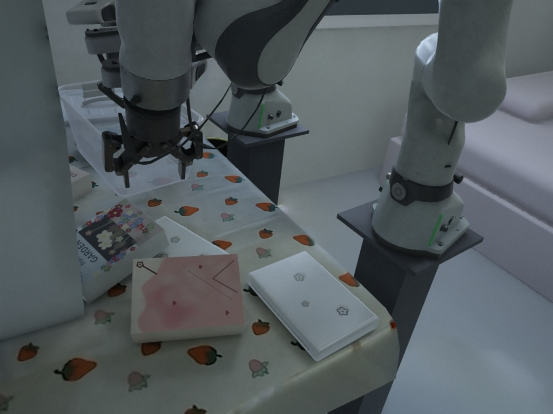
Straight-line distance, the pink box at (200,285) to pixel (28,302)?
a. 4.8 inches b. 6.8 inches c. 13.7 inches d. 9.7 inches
d.

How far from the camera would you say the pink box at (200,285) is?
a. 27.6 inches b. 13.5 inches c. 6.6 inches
a.

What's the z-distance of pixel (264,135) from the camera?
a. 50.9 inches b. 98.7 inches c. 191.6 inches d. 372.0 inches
a.

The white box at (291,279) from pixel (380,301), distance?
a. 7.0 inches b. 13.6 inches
b.

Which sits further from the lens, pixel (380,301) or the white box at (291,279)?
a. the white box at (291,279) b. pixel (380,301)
b.

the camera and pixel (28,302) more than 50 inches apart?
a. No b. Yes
a.

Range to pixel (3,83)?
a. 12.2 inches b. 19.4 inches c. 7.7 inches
b.

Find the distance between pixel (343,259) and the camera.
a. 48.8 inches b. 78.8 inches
b.

